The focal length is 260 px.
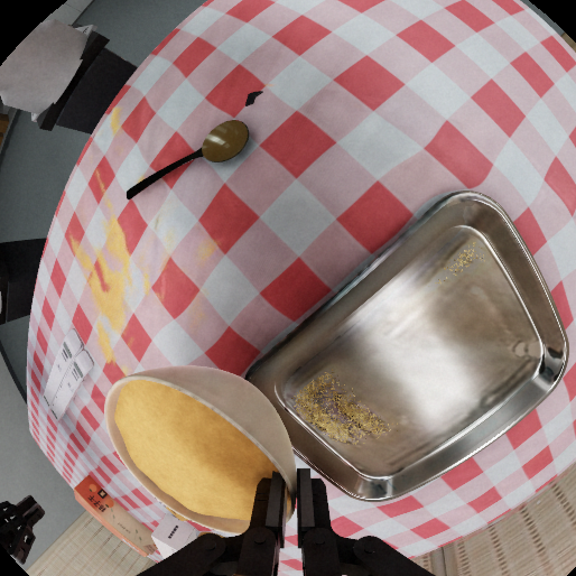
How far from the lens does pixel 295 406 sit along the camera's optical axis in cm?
20.9

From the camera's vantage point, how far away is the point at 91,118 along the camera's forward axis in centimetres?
29.4

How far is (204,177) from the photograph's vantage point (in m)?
0.197

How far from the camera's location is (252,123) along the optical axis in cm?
18.0

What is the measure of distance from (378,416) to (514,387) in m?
0.131

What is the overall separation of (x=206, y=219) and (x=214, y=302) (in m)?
0.068

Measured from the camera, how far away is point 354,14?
139 millimetres

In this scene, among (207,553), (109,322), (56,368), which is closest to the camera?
(207,553)

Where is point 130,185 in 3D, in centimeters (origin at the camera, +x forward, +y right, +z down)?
(21.7, -15.7, -10.4)

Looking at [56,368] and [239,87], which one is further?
[56,368]

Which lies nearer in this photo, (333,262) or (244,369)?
(333,262)

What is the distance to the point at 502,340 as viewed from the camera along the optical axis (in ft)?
0.516

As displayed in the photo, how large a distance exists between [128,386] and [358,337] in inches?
6.12

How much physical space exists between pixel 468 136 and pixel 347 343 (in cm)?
18.8

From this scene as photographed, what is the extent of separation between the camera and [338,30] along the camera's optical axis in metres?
0.147

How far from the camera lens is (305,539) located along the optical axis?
0.064 metres

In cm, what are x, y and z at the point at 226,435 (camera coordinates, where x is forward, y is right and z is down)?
(10.4, -2.8, 6.6)
